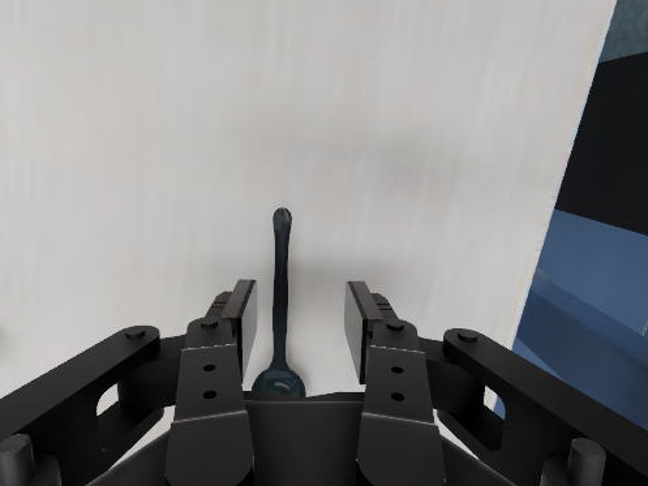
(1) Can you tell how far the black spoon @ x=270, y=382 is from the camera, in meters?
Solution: About 0.22 m.
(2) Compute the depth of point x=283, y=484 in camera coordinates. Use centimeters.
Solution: About 6 cm.
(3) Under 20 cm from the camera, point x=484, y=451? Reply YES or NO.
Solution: YES.
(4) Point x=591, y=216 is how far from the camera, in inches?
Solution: About 14 in.
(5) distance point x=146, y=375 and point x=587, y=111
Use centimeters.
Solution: About 43 cm.
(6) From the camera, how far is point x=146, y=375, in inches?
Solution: About 4 in.
